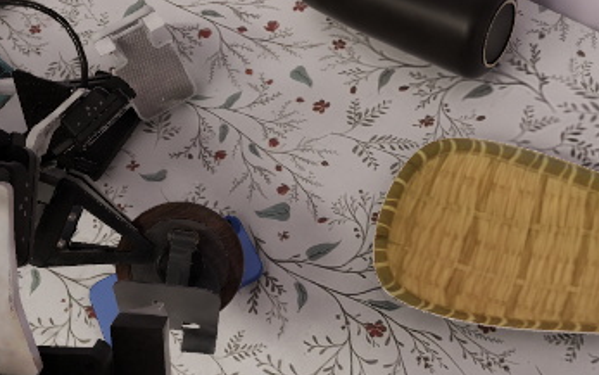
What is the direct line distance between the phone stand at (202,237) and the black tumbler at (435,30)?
28.5 cm
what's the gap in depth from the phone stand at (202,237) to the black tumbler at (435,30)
9.8 cm
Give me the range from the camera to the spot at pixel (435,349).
58.5 cm
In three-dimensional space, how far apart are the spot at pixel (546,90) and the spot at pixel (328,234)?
25.4 cm
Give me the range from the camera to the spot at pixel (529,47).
73.0 cm
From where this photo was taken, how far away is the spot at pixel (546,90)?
69.8 cm
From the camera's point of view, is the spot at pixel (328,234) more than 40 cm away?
Yep
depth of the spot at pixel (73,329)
66.1 cm
